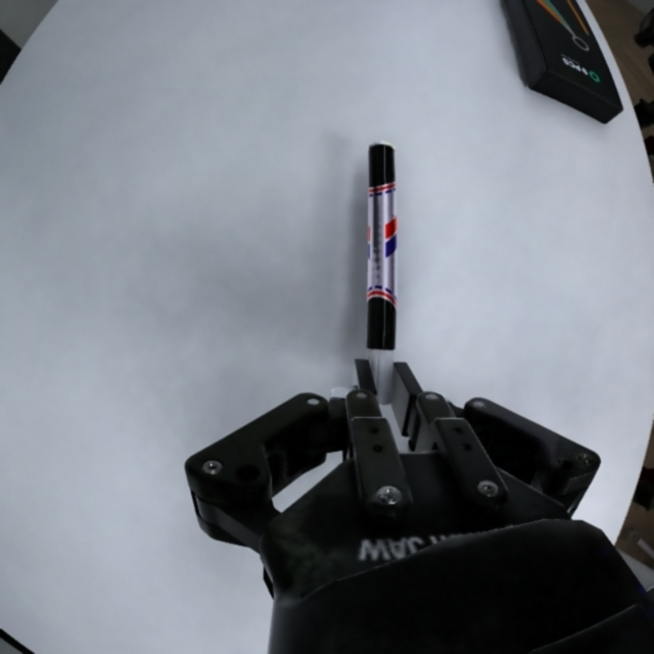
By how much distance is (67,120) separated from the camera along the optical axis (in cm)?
20.8

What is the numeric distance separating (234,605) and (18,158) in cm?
45.6

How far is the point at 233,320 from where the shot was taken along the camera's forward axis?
0.20 meters

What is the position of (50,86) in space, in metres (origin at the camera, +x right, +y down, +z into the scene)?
(-0.300, -0.261, 0.210)

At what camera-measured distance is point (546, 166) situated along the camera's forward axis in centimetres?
20.7

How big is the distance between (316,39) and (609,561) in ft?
1.09

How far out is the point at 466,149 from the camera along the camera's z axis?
0.21 meters

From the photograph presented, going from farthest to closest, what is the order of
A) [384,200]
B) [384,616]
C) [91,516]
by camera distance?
[91,516]
[384,200]
[384,616]

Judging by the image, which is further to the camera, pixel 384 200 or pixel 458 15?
pixel 458 15

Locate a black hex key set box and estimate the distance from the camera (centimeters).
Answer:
(585, 83), 17.7 centimeters

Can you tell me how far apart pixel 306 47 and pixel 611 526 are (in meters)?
0.51

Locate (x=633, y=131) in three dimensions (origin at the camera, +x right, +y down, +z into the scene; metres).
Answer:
(0.327, -0.209, 0.210)

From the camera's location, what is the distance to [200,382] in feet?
0.66

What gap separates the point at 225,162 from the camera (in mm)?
206

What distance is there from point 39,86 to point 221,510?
0.46 metres

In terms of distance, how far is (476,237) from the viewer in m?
0.20

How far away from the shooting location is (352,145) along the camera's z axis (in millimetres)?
207

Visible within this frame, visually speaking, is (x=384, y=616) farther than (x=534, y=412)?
No
